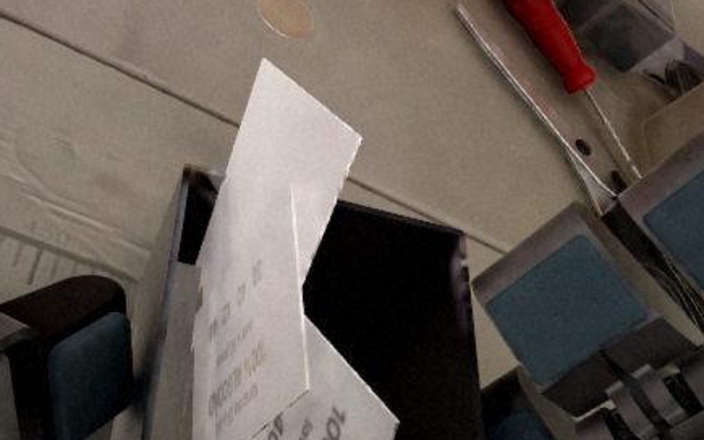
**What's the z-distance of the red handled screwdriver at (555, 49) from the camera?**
Approximately 388 millimeters.

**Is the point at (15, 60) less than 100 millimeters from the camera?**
No

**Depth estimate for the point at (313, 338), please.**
About 99 millimeters.

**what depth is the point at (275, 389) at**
That's 100 millimeters.

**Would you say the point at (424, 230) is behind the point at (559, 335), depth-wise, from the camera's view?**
Yes

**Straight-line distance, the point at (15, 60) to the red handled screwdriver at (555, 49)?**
~271 millimeters

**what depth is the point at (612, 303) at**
Maybe 128 millimeters.

